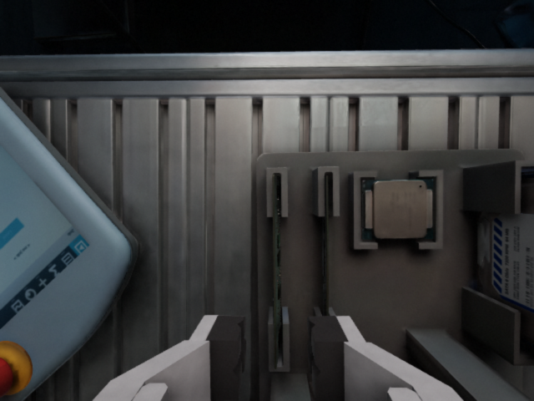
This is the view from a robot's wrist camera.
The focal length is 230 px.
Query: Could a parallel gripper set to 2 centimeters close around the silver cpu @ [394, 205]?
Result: no
